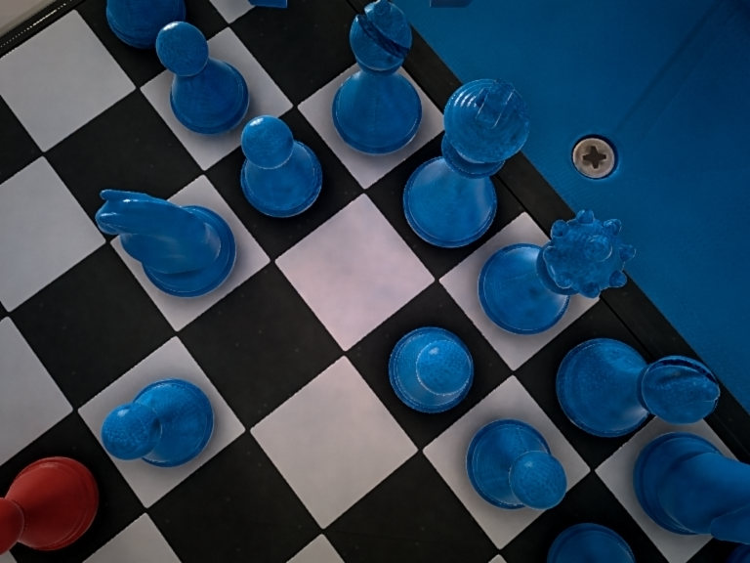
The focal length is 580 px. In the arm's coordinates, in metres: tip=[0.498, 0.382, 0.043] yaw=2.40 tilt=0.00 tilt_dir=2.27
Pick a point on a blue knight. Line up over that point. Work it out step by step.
Blue knight: pixel (201, 244)
Spot straight below the gripper: (324, 123)
Error right in the picture ~ -0.017 m
Error up in the picture ~ -0.028 m
Picture right, in the arm's axes = (cos(yaw), sin(yaw)) = (cos(2.40), sin(2.40)) = (-0.737, 0.675)
Picture up, in the arm's axes = (-sin(yaw), cos(yaw)) = (-0.675, -0.737)
Move = error right * picture right + error up * picture up = -0.017 * (-0.737, 0.675) + (-0.028) * (-0.675, -0.737) = (0.031, 0.009) m
New position = tip + move = (0.498, 0.382) + (0.031, 0.009) = (0.529, 0.391) m
Length of the move = sqrt(0.031**2 + 0.009**2) = 0.032 m
Lined up before the move (within 0.02 m)? 0.032 >= 0.02, so no
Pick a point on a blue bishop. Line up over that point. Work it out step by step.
Blue bishop: pixel (383, 41)
Spot straight below the gripper: (324, 123)
Error right in the picture ~ 0.011 m
Error up in the picture ~ 0.001 m
Picture right, in the arm's axes = (cos(yaw), sin(yaw)) = (cos(2.40), sin(2.40)) = (-0.737, 0.675)
Picture up, in the arm's axes = (-sin(yaw), cos(yaw)) = (-0.675, -0.737)
Move = error right * picture right + error up * picture up = 0.011 * (-0.737, 0.675) + 0.001 * (-0.675, -0.737) = (-0.009, 0.007) m
New position = tip + move = (0.498, 0.382) + (-0.009, 0.007) = (0.489, 0.389) m
Length of the move = sqrt((-0.009)**2 + 0.007**2) = 0.011 m
Lined up before the move (within 0.02 m)? 0.011 < 0.02, so yes
